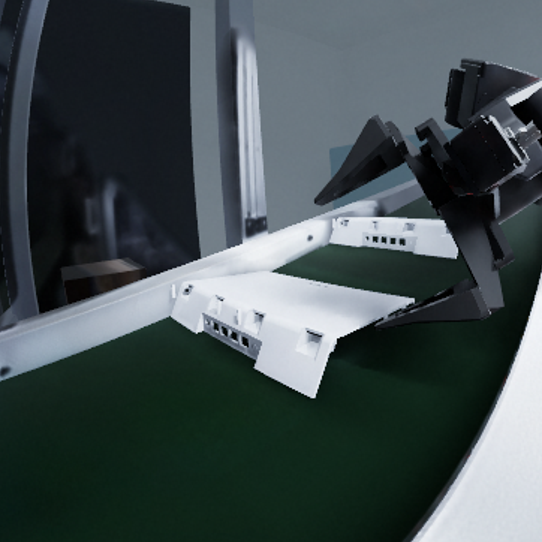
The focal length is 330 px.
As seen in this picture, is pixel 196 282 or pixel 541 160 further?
pixel 196 282

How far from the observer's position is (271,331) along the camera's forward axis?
265mm

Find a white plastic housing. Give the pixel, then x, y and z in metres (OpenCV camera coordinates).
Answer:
(280,313), at (0.008, 0.036, 0.279)

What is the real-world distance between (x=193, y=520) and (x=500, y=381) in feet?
0.662

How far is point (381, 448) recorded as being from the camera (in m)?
0.166

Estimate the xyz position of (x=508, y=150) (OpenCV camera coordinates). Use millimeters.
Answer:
(87, -40, 93)

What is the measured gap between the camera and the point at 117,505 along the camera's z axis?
5.82 inches

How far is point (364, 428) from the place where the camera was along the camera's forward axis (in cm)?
18.4

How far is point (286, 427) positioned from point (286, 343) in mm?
68

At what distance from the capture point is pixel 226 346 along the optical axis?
310mm

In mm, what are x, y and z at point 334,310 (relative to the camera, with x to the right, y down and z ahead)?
(55, 35, 284)

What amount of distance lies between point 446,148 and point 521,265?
11.49 inches

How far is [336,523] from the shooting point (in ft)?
0.420

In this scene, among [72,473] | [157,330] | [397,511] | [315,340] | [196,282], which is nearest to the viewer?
[397,511]

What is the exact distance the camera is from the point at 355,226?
0.517 metres

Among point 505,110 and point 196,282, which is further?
point 196,282

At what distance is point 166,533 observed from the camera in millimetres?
131

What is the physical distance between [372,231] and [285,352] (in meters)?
0.305
